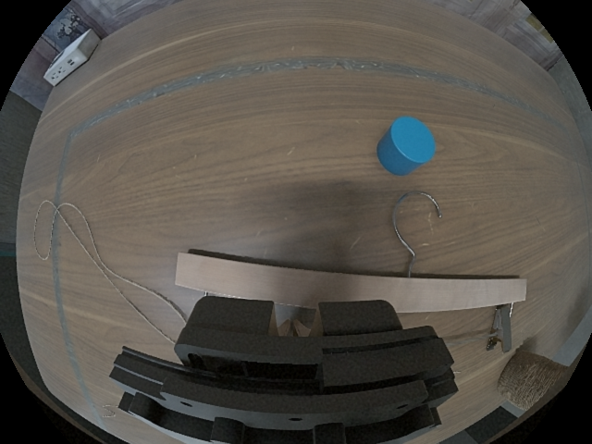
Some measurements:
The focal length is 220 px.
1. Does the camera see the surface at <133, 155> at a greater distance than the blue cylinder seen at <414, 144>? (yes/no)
Yes.
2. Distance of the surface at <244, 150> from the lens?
~17.0 centimetres.
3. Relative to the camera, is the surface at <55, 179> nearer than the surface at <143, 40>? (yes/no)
Yes.
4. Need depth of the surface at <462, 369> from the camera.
~14.6 centimetres.
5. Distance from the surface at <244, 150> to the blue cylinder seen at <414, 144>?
~13.4 centimetres.
